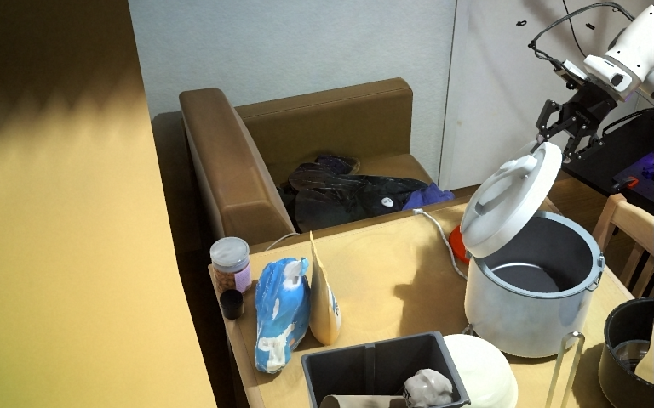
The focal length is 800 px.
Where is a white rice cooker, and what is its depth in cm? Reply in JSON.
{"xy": [534, 277], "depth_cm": 176.8}
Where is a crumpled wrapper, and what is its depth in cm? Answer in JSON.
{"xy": [422, 396], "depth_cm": 117.3}
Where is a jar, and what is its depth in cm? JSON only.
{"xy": [239, 280], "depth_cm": 179.4}
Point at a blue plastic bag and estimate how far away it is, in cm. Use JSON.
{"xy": [273, 354], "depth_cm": 161.0}
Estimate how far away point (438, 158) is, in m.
3.011
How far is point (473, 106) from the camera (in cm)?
306.3
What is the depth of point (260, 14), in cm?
241.6
